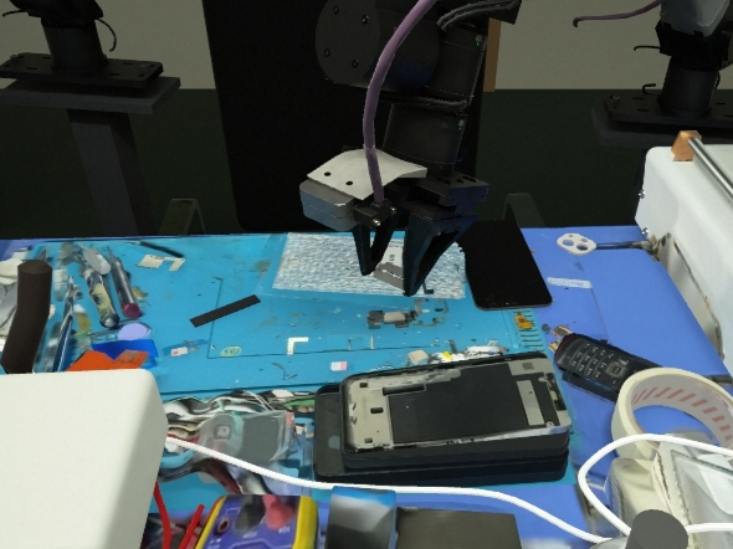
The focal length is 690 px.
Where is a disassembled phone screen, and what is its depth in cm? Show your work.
Pixel: (401, 420)
Endpoints: (341, 409), (564, 399)
Span in the image = sqrt((564 - 341)**2 + (409 - 399)**2) = 223 px
True span ~ 14.9 cm
Depth = focal length * true span / span in the image = 690 * 14.9 / 223 = 46.1 cm
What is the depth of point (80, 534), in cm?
30.3
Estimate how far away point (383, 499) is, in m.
0.408
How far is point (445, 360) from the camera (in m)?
0.552
